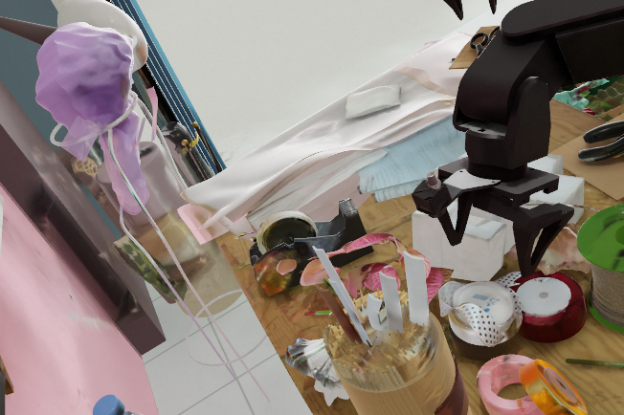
is the polka dot ribbon roll @ [476, 324] over 3.9cm wide
Return a boolean.
true
The orange ribbon roll @ [549, 386] is how far from the camera? Roughly is fine. Tell me briefly.
Maybe 60cm.
What's the distance from my viewpoint to the purple wrapped bouquet @ [69, 56]? Roughly is fine. Tell me briefly.
118cm.
The wrapping sheet @ [273, 164] is how far from the camera? Roughly is fine. Tell me briefly.
111cm or so.
